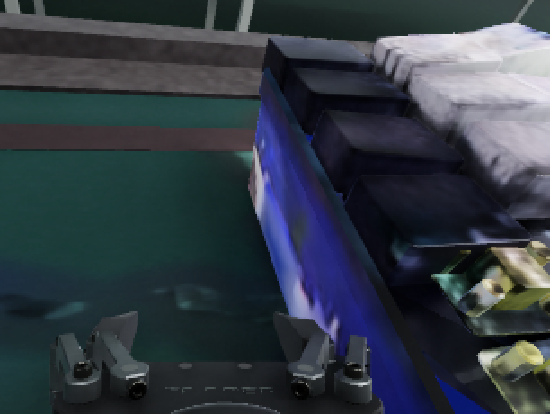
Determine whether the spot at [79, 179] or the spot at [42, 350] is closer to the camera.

The spot at [42, 350].

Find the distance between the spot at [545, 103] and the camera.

Around 239mm.

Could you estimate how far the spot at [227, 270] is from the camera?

Around 281mm.

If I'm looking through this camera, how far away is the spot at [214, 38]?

Around 488mm.

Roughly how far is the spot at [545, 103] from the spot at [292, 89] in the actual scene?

Around 136mm.

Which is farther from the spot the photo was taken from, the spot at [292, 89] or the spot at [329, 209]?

The spot at [292, 89].

